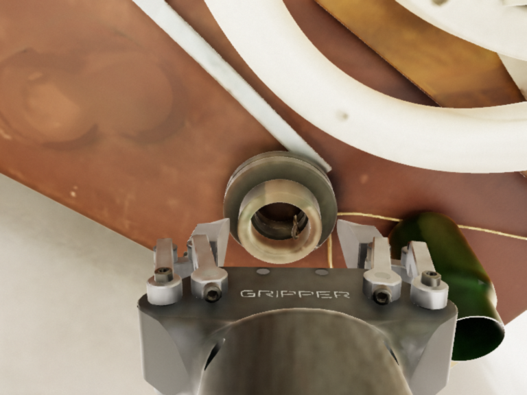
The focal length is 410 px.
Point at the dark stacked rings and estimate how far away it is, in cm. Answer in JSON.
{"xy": [272, 162], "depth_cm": 23.3}
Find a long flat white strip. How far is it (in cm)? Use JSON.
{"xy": [182, 32], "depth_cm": 21.4}
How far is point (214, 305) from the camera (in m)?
0.118
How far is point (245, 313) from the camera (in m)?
0.114
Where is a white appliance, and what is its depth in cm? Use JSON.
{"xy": [286, 47], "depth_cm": 14.8}
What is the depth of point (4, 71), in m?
0.227
